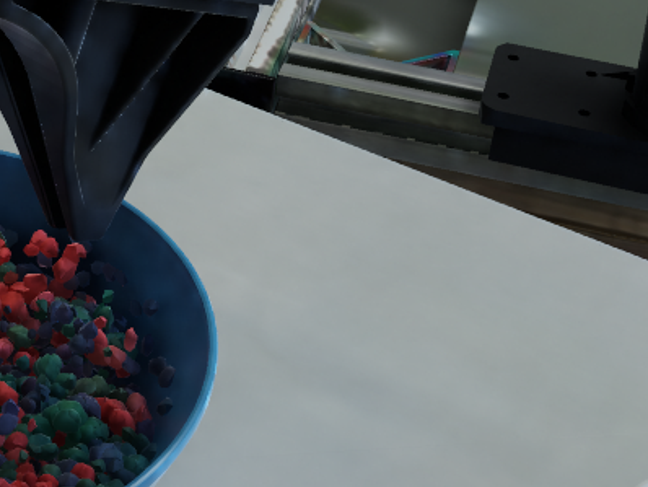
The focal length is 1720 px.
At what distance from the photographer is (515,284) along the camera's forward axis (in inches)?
23.80

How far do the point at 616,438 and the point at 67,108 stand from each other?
0.22m

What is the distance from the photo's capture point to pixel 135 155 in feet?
1.52

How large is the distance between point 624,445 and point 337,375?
9.3cm

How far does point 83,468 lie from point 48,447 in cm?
1.2

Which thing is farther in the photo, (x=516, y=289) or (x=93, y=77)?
(x=516, y=289)

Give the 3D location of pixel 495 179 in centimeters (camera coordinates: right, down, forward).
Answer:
(8.9, -3.3, 89.7)

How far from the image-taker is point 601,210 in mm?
884

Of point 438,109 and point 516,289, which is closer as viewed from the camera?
point 516,289

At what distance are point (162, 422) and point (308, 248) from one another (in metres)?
0.15

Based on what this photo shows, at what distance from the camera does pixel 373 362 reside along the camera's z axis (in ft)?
1.84

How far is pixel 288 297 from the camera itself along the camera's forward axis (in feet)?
1.91

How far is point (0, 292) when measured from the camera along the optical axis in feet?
1.66

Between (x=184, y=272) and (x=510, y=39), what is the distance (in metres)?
0.49

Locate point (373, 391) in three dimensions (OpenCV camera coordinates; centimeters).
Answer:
(1.6, 4.7, 54.9)

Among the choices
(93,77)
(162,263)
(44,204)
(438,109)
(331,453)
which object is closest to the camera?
(93,77)

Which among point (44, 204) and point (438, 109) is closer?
point (44, 204)

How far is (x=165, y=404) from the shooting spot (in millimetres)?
466

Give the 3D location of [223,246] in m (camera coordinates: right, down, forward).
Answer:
(-0.035, 0.001, 0.602)

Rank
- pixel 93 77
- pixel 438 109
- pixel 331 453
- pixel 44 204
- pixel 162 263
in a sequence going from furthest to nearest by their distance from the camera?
1. pixel 438 109
2. pixel 331 453
3. pixel 162 263
4. pixel 44 204
5. pixel 93 77

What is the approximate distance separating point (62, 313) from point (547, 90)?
0.42 metres

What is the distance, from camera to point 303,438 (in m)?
0.53

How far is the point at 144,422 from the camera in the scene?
0.47 metres
